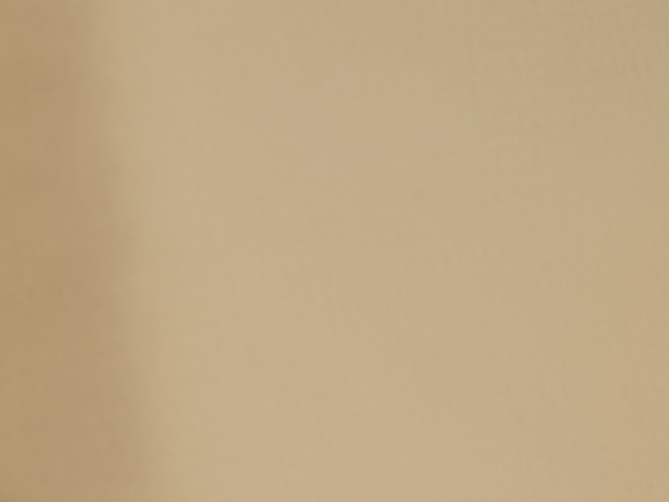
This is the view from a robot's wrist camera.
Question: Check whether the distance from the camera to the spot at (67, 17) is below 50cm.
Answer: yes

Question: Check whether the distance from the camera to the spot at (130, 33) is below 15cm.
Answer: no

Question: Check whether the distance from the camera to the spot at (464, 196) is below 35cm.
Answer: yes

